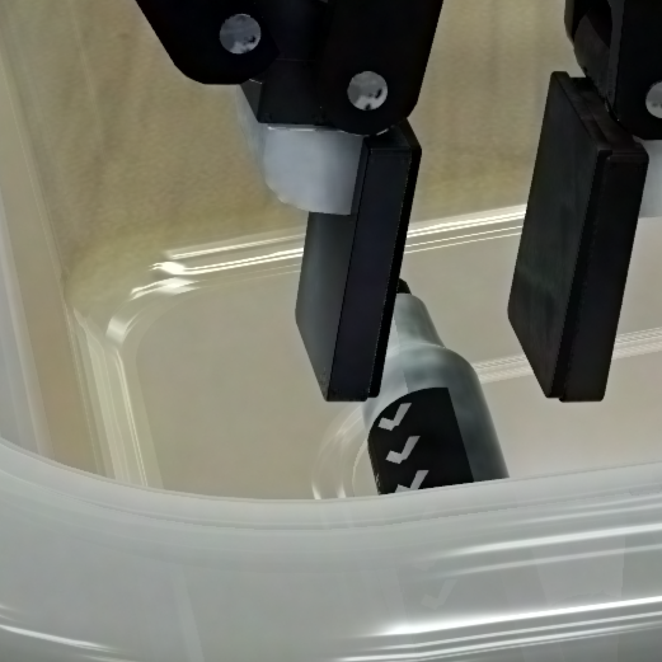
i need the depth for the point at (615, 155)
Measure in centimeters. Answer: Around 28.9 centimetres.
How far is the point at (280, 85) from where the picture was taken (centimeters)? Answer: It's roughly 28.0 centimetres from the lens.
What's the distance to the point at (397, 454) from the camera position (centimeters)? Answer: I'd estimate 32.0 centimetres.
At what distance from the camera does the point at (399, 121) appear (centimeters)? Answer: 28.0 centimetres.
How far away does the point at (582, 262) sit from the point where this was shot (centimeters)? Answer: Maybe 29.6 centimetres.
Please report the distance between the lens and the point at (600, 80). Measure in centimeters. Answer: Depth: 29.1 centimetres.
